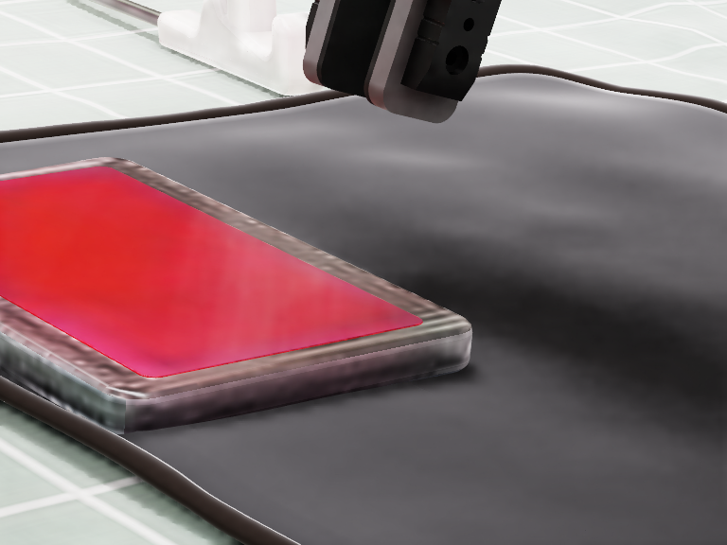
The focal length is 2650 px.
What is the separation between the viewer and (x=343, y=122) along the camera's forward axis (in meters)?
0.703

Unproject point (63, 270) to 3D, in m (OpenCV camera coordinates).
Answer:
(-0.061, 0.000, 0.538)

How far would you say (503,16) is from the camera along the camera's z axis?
869mm

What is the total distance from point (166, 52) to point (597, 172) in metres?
0.166

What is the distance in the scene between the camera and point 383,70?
1.846ft

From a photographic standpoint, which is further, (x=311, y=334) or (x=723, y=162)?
(x=723, y=162)

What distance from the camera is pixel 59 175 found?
1.972 feet

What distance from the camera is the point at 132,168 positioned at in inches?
24.09

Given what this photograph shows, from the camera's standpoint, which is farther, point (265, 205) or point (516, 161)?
point (516, 161)

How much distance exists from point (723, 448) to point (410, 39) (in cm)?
11.8

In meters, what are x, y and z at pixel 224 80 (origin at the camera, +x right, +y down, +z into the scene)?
(-0.040, -0.055, 0.756)

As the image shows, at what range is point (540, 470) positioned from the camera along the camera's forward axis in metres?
0.484

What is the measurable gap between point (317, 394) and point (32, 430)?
2.14 inches

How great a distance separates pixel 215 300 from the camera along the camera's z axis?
52.8cm

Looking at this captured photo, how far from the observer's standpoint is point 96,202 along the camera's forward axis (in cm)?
58.4

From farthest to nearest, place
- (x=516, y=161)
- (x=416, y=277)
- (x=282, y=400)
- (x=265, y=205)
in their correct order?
1. (x=516, y=161)
2. (x=265, y=205)
3. (x=416, y=277)
4. (x=282, y=400)

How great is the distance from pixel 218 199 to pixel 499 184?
7.5 cm

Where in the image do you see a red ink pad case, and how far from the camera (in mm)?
(127, 338), 504 mm
